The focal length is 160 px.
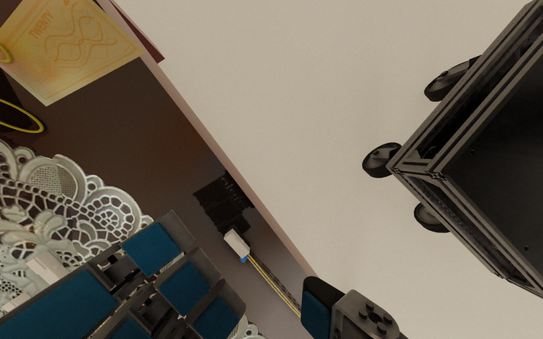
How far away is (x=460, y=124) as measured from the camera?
16.26 inches

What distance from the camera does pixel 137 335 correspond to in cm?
7.5

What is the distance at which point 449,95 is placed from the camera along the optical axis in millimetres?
402

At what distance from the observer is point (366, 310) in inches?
3.20

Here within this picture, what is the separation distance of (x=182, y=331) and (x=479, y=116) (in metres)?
0.551

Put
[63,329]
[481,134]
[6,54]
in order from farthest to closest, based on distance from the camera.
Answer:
[481,134] → [6,54] → [63,329]

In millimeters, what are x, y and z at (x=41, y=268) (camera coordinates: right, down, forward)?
(-209, 90, 142)

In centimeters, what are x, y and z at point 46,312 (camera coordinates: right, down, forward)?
(-8.4, 5.4, 5.9)

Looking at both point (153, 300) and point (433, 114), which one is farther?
point (433, 114)

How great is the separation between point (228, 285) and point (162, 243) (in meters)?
0.054

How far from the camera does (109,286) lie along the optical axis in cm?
7.8

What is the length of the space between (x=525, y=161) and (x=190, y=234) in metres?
0.569

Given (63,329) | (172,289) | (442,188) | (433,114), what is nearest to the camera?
(63,329)

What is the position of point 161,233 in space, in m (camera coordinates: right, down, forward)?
(-0.062, 0.036, 0.088)

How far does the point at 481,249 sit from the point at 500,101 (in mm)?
395

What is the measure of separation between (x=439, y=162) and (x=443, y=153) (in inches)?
0.72

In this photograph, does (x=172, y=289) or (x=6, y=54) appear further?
(x=6, y=54)

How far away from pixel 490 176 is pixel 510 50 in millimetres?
350

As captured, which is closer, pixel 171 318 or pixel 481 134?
pixel 171 318

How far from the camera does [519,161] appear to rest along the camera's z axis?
0.294 m

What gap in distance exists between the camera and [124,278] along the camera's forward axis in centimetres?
8.8

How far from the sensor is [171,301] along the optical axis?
0.286ft

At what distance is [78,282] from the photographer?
2.66 inches
